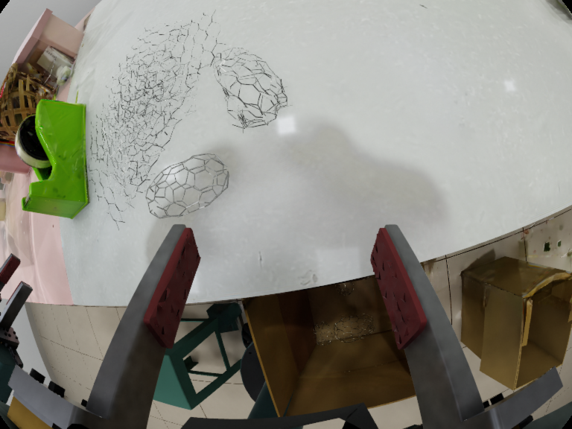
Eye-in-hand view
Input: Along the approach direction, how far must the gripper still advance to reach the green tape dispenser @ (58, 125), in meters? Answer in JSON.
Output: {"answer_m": 0.170}
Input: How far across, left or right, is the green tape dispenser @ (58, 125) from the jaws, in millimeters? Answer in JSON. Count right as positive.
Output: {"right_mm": -304}
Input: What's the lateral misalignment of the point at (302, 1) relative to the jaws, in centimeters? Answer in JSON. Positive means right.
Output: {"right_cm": 1.7}
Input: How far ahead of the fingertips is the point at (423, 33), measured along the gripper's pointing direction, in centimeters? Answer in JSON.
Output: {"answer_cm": 16.1}
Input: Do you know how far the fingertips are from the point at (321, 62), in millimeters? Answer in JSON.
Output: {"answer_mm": 173}
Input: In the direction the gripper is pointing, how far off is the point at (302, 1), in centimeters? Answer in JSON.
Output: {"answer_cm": 21.4}
